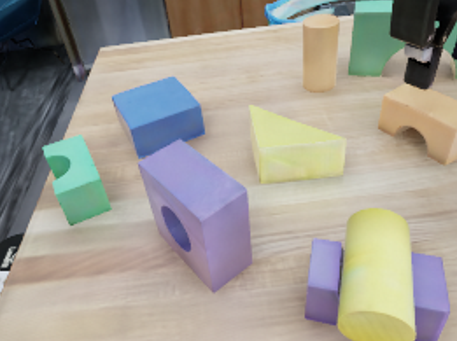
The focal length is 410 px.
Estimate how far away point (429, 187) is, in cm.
33.8
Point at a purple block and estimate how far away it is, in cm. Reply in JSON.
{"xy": [214, 219], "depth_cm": 24.3}
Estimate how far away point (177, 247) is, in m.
0.303
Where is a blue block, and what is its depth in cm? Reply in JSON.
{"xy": [156, 112], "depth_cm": 40.3}
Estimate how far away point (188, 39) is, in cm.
63.0
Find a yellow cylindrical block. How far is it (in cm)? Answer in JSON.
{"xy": [386, 289], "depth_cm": 21.2}
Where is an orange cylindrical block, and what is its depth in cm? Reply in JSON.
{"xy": [319, 70], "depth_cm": 45.1}
